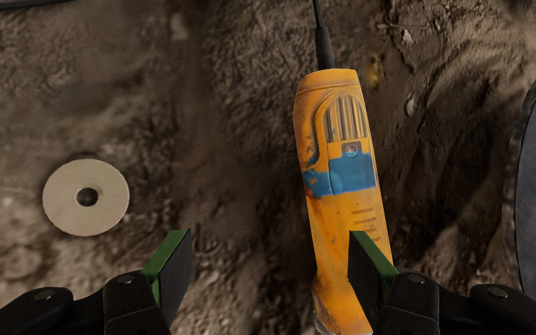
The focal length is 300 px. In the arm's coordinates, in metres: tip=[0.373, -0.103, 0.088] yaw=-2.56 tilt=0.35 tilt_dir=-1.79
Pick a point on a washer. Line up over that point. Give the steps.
Washer: at (64, 194)
Where the gripper would land: (229, 217)
Error right in the image ≈ -0.130 m
Error up in the image ≈ 0.021 m
Image right, in the arm's axes = (cos(yaw), sin(yaw)) = (cos(-2.56), sin(-2.56)) = (-0.836, -0.549)
Image up, in the arm's axes = (-sin(yaw), cos(yaw)) = (0.549, -0.836)
Move = error right * image right + error up * image up = -0.130 * (-0.836, -0.549) + 0.021 * (0.549, -0.836) = (0.120, 0.054) m
Target = tip + move = (0.373, -0.103) + (0.120, 0.054) = (0.493, -0.049) m
Distance to move = sqrt(0.120^2 + 0.054^2) = 0.132 m
Lined up before moving (within 0.02 m)? 0.132 >= 0.02, so no
